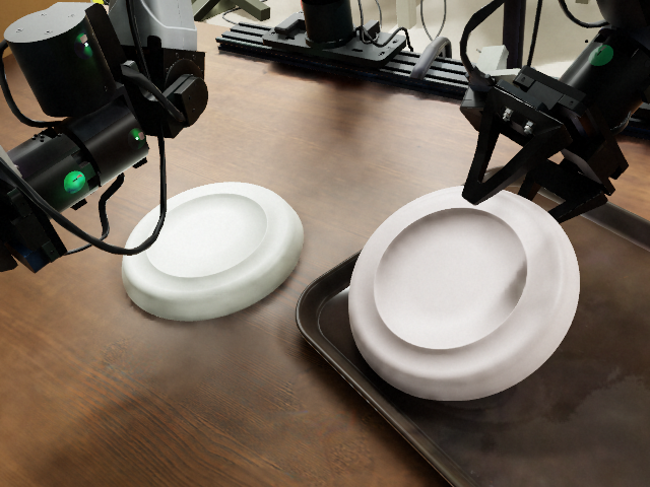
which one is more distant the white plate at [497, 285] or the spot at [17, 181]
the white plate at [497, 285]
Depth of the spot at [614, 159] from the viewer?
0.471 meters
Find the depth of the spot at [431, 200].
0.532 meters
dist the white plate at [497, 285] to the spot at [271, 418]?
0.197 meters
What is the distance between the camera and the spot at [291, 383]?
0.509 meters
